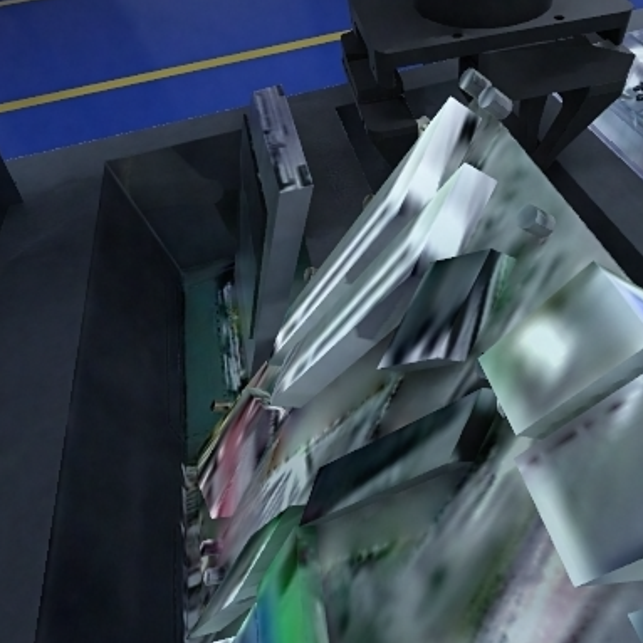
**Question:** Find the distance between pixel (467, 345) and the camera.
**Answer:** 11.8cm

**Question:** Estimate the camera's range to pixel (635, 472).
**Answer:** 5.2cm

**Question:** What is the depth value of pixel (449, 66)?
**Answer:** 29.1cm

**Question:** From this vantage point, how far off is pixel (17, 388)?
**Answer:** 20.8cm

